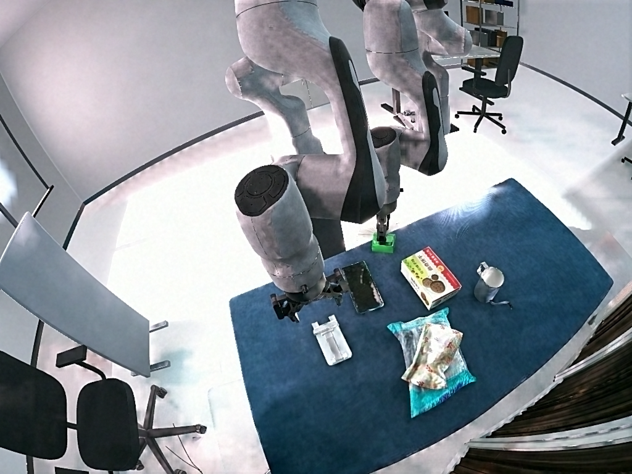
The range from the camera to the white stand @ [334, 352] is 62.6 cm.
Of the cream snack bag @ [431, 370] and pixel [239, 17], the one farther from the camera is the cream snack bag @ [431, 370].
Of the chair @ [106, 400] and the silver metal cup @ [492, 274], the one with the larger depth is the chair.
The estimated depth of pixel [140, 357] from the camera is 138.8 cm.
The black smartphone @ [359, 275] has a depth from the camera of 77.8 cm.
